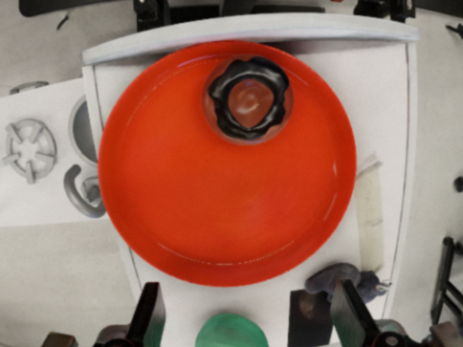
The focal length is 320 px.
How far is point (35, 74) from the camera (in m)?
0.94
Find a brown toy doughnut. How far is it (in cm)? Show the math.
Pixel: (255, 109)
Edges: (200, 99), (293, 99)
Size in pixels = 293 - 200 = 93 px
Actual size: about 5.8 cm
Distance from the camera = focal length * actual size / size in pixels = 320 * 5.8 / 93 = 20.0 cm
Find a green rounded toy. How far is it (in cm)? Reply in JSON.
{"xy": [242, 344], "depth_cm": 23.5}
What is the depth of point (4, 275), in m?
1.19
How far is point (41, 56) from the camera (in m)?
0.92
